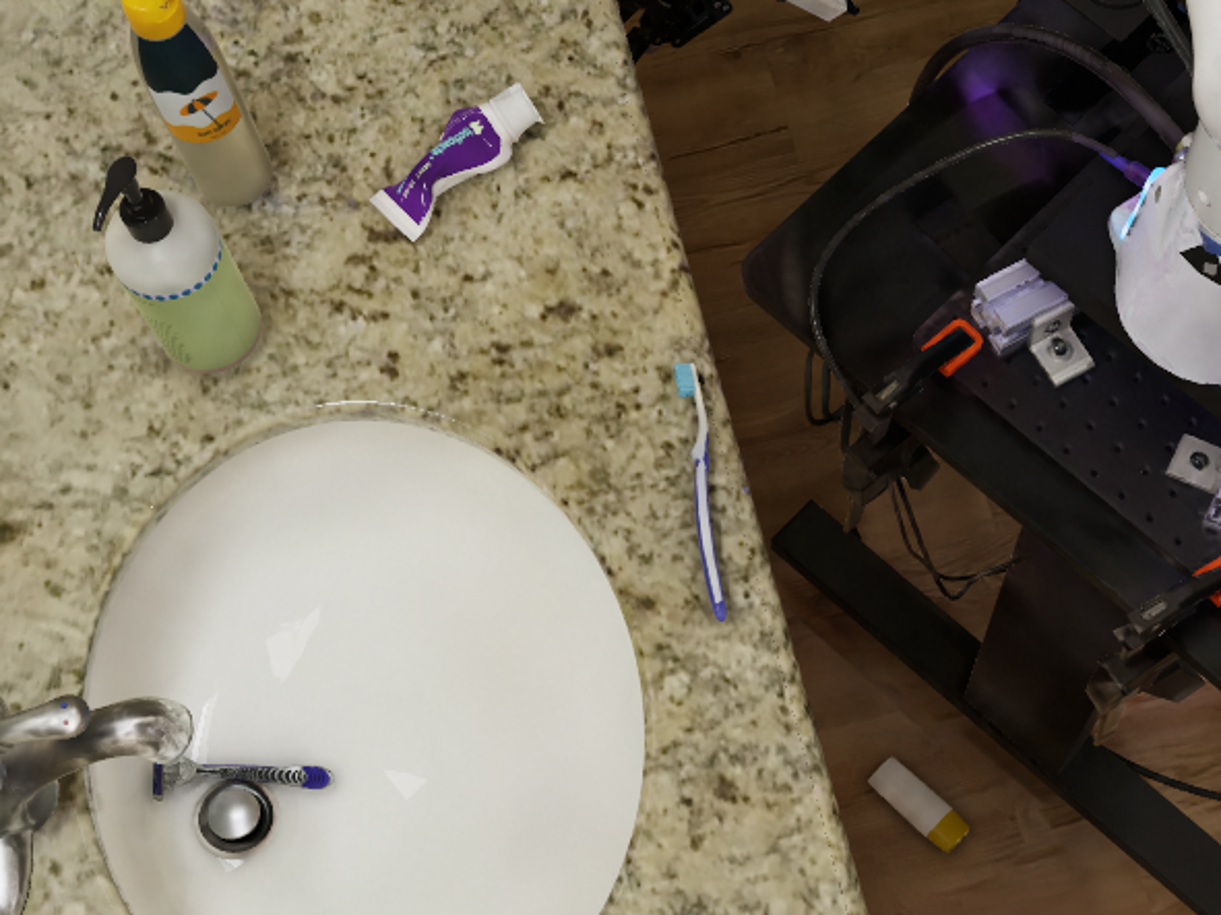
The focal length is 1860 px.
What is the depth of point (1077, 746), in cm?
187.0
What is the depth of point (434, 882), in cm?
125.7
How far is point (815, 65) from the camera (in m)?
2.277
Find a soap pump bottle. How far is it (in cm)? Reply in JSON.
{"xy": [193, 269], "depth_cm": 111.8}
